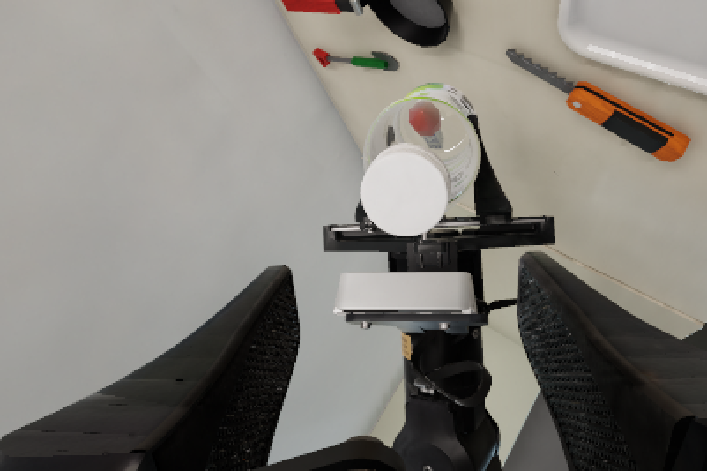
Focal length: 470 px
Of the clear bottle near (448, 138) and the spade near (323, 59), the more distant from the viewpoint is the spade.
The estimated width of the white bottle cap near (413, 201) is 0.04m.
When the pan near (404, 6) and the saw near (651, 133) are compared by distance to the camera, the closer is the saw.
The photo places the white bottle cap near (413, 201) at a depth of 0.21m.
